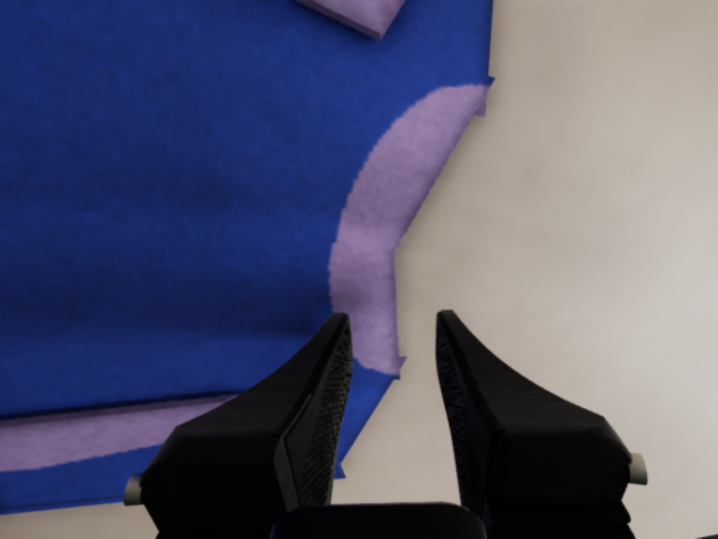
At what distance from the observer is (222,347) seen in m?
0.14

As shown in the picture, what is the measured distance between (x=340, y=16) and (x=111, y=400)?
0.497 feet

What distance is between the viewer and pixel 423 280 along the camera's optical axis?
145 millimetres

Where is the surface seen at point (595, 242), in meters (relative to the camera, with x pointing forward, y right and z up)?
(0.153, 0.117, 0.013)

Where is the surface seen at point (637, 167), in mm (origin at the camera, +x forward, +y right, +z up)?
(140, 127, 46)

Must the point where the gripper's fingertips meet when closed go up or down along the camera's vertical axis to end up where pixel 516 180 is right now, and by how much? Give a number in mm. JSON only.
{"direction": "up", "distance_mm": 61}

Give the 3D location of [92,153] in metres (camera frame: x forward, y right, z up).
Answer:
(0.103, -0.073, 0.032)

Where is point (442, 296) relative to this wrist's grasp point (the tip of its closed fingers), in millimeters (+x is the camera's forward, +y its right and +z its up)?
(23, 25, 12)

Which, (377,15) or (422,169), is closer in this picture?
(377,15)

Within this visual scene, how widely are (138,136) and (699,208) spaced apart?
0.24 meters

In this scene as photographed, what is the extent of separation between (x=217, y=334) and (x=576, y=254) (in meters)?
0.16

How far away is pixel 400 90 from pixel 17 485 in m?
0.20

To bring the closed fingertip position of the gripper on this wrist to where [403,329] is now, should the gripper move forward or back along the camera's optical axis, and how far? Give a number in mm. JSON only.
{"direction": "forward", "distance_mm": 27}

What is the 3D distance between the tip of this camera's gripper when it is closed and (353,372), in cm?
3.7

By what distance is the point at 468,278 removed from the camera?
14.8cm

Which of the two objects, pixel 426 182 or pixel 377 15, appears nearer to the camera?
pixel 377 15

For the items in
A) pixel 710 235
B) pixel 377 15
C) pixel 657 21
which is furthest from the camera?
pixel 710 235

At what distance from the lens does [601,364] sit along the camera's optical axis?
192 mm

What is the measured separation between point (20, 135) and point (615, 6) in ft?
0.62

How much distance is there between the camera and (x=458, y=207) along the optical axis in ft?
0.44

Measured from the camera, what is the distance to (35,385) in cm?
12.9

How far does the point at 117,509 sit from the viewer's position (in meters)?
0.17

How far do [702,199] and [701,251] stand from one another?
34 mm

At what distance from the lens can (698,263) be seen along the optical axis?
172mm

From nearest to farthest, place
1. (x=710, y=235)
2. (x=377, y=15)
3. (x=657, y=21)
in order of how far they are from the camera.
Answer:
(x=377, y=15) < (x=657, y=21) < (x=710, y=235)

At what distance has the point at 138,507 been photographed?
168 millimetres

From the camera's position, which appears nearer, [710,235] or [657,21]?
[657,21]
